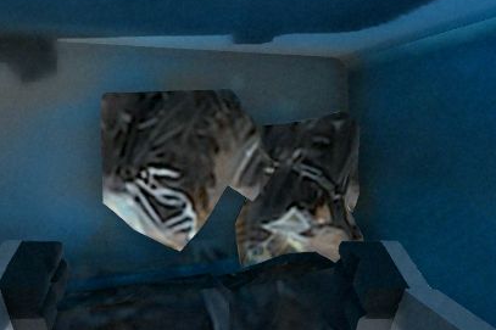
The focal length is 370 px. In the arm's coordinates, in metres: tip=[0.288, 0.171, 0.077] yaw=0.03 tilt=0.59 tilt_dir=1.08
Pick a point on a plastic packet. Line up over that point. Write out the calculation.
Plastic packet: at (195, 160)
Where the gripper would land: (161, 217)
Offset right in the picture ~ 0.012 m
Offset up in the picture ~ 0.024 m
Picture right, in the arm's axes = (cos(yaw), sin(yaw)) = (cos(0.03), sin(0.03)) = (1.000, 0.030)
Picture up, in the arm's axes = (-sin(yaw), cos(yaw)) = (-0.030, 1.000)
Move = offset right * picture right + offset up * picture up = 0.012 * (1.000, 0.030) + 0.024 * (-0.030, 1.000) = (0.011, 0.024) m
New position = tip + move = (0.288, 0.171) + (0.011, 0.024) = (0.299, 0.195) m
Distance to move = sqrt(0.011**2 + 0.024**2) = 0.026 m
Lined up to begin with (within 0.02 m)? 0.026 >= 0.02, so no
